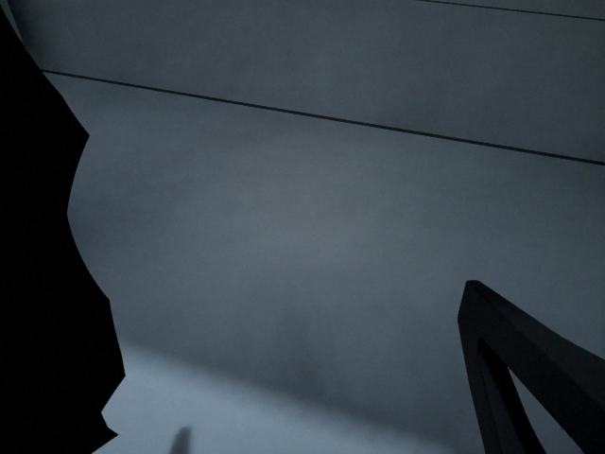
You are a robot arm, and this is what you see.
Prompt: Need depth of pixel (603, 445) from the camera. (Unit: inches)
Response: 2.8 in.

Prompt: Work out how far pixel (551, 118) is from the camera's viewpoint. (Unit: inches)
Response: 12.5 in.

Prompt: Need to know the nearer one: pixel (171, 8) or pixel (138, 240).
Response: Pixel (138, 240).

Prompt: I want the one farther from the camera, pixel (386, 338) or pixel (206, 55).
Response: Pixel (206, 55).

